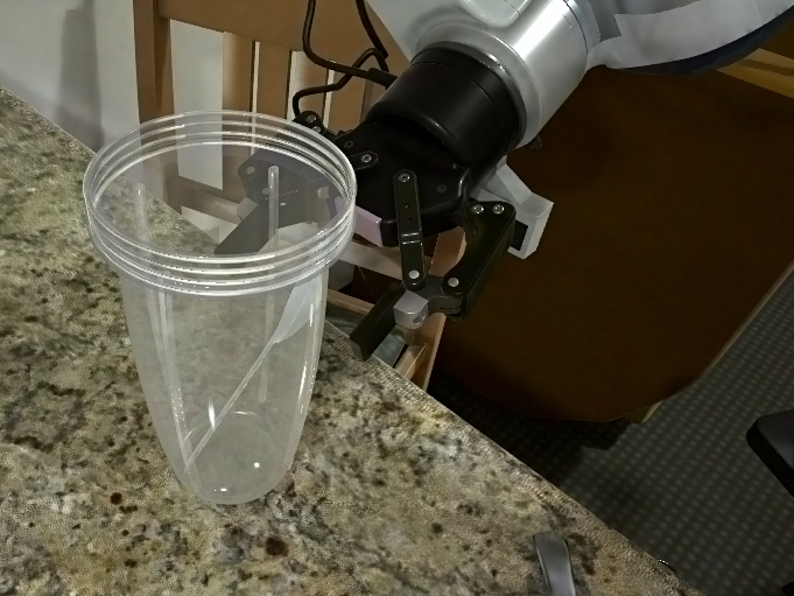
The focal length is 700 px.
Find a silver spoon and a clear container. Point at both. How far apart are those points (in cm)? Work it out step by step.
Silver spoon: at (564, 587), depth ≈ 35.0 cm
Clear container: at (209, 225), depth ≈ 34.0 cm
Difference in the image plane ≈ 25.1 cm
Depth difference = 35.0 - 34.0 = 1.0 cm
Distance = sqrt(difference in the image plane^2 + depth difference^2) = sqrt(25.1^2 + 1.0^2) = 25.1 cm
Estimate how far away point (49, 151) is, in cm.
62.1
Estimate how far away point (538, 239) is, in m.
0.457
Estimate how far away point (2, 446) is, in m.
0.401
